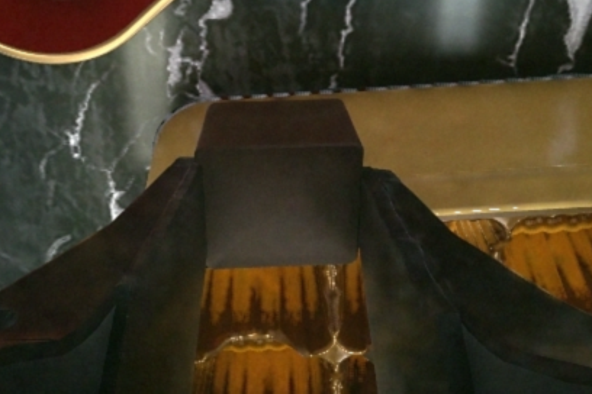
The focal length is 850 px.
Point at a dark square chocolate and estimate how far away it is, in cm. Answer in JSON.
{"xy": [303, 175], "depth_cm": 14.3}
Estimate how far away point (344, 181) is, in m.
0.144
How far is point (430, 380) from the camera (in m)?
0.090
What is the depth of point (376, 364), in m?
0.137
